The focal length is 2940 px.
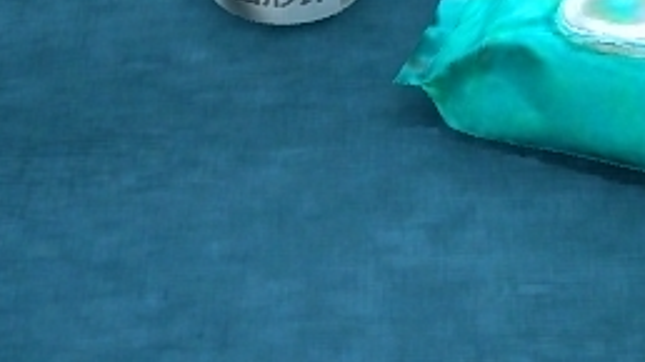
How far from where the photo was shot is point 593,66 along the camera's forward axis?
3.132ft

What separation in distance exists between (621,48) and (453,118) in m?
0.070

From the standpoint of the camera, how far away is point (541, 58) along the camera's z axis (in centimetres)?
96.3

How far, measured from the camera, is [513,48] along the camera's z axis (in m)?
0.966

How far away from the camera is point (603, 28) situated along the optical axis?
0.948 metres

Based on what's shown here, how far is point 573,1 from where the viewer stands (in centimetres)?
96.1

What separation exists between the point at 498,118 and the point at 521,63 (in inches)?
0.94

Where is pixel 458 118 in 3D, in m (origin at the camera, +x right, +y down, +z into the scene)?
(0.046, -0.021, 0.989)

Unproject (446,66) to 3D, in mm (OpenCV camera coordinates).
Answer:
(41, -38, 983)

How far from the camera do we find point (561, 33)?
3.144 ft

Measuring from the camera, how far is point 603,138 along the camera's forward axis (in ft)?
3.158

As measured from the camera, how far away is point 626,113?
3.130ft

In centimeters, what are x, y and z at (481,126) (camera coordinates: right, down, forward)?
(5.3, -1.8, 98.7)

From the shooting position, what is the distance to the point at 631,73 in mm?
949
